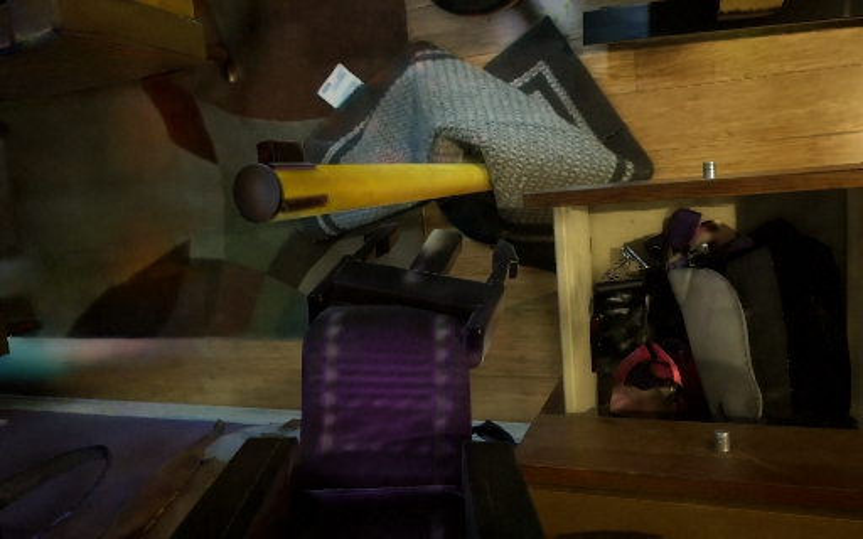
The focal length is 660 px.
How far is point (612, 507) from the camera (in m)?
0.54
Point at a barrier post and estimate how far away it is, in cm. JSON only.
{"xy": [327, 191], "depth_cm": 79.4}
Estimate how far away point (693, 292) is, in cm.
71.3
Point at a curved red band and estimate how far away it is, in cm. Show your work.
Pixel: (646, 381)
Edges: (637, 388), (668, 356)
Apparent size = √((668 − 637)² + (388 − 356)²) = 45 px
Real size ≈ 5.2 cm
Distance = focal length × real size / apparent size = 660 × 5.2 / 45 = 76.3 cm
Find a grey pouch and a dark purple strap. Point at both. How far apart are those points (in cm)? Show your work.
Grey pouch: at (712, 347), depth ≈ 70.7 cm
Dark purple strap: at (680, 221), depth ≈ 76.6 cm
Difference in the image plane ≈ 14.0 cm
Depth difference = 76.6 − 70.7 = 5.9 cm
Total distance = √(difference in the image plane² + depth difference²) = √(14.0² + 5.9²) = 15.2 cm
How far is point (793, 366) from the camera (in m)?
0.70
